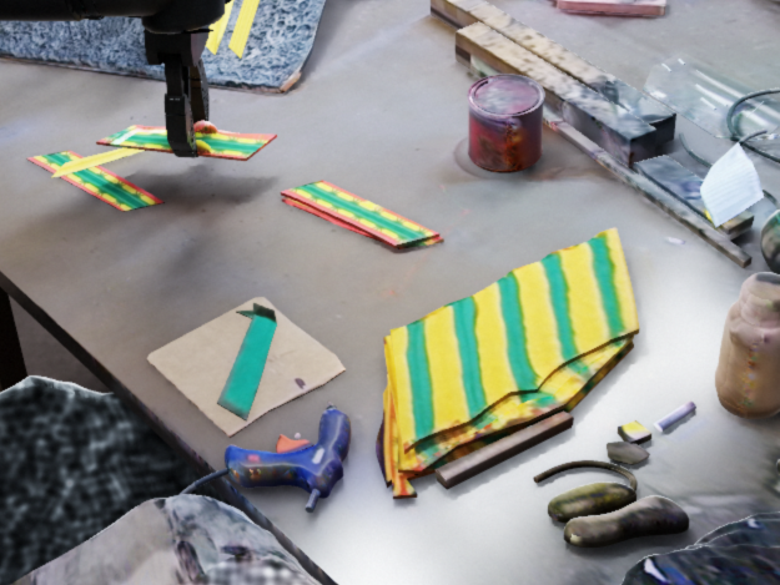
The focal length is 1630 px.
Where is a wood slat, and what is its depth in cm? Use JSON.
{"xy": [563, 104], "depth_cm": 200.9}
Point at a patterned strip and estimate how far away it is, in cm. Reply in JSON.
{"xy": [219, 139], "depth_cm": 195.9}
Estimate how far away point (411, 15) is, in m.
2.262
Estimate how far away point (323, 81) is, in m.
2.149
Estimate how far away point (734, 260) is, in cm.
180.9
